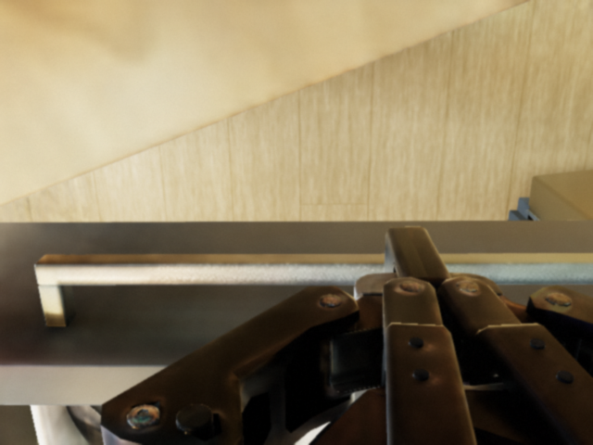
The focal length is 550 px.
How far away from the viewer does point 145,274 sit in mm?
229

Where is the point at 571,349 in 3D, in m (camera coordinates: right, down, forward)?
(0.058, 0.027, 0.116)

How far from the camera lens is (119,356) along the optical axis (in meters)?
0.22

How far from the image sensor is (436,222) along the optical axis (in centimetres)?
35.5

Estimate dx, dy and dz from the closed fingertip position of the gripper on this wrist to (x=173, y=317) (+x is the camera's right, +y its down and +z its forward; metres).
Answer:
(-0.088, 0.032, 0.076)

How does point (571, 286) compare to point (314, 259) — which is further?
point (571, 286)

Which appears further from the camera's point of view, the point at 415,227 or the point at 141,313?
the point at 141,313

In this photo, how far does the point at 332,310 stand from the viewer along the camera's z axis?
116mm

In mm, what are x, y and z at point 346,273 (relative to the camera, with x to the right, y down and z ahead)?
(21, 21, 227)

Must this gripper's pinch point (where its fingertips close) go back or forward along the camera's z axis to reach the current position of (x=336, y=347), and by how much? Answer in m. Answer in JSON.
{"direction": "back", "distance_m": 0.056}

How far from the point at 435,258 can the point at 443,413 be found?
6.8 cm

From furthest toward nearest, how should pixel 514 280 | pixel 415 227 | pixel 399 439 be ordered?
1. pixel 514 280
2. pixel 415 227
3. pixel 399 439

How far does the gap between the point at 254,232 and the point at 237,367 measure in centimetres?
24.7

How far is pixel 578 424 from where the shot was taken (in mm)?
78

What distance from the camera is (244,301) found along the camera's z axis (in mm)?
259

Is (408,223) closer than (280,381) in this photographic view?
No

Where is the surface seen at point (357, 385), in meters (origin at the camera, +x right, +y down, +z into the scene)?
(0.013, 0.036, 0.121)

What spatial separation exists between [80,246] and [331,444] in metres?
0.28

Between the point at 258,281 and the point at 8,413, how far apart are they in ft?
0.73

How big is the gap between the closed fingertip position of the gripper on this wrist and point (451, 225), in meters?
0.19

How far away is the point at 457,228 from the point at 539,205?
28.34 inches

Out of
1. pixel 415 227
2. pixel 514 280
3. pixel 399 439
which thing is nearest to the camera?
pixel 399 439

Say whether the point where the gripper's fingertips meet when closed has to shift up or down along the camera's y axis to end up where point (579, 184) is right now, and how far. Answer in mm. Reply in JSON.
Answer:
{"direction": "up", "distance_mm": 77}

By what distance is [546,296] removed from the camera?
12.0 cm

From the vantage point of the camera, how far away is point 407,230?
161 mm

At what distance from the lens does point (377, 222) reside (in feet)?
1.17

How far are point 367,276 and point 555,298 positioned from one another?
0.145ft
